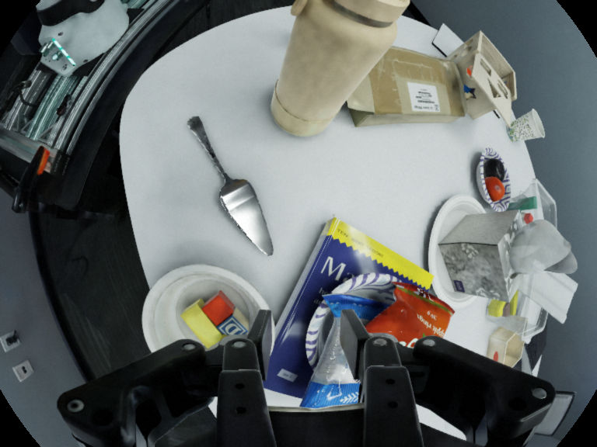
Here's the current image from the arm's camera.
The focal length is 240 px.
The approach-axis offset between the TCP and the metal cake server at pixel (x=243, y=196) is 17.5cm.
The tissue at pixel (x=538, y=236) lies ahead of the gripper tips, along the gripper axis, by 9.5cm.
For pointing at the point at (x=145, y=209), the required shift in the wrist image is up.
